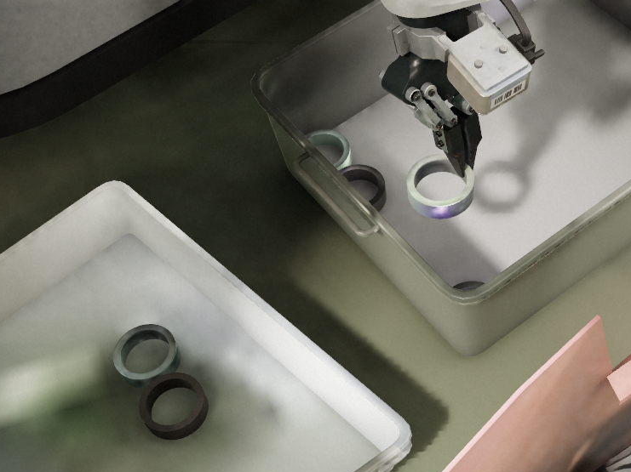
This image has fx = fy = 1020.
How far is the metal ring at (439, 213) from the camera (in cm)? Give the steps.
True size ~ 5.2 cm
Edge pixels: (407, 188), (474, 184)
Size in the image = sqrt((474 - 407)**2 + (188 - 184)**2) = 67 px
Depth = focal length * true size / size in the image = 1020 * 5.2 / 67 = 79.2 cm
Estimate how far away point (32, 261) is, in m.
0.882
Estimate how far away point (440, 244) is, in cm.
90.0
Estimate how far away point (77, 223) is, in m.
0.894
